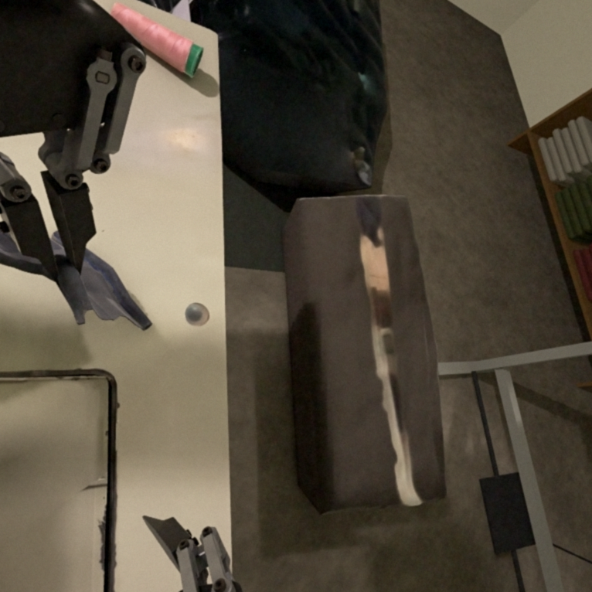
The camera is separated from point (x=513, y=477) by 158.6 centimeters.
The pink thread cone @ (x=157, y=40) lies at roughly 47.3 centimeters from the camera.
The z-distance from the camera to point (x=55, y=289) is 36.4 centimeters.
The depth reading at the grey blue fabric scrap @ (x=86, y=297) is 20.5 centimeters.
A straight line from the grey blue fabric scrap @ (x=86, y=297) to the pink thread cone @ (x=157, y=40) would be 41.4 centimeters long.
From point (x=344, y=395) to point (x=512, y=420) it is 90.0 centimeters.
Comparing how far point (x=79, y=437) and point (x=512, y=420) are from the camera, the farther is point (x=512, y=420).
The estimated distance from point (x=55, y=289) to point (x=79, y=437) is 13.7 centimeters.
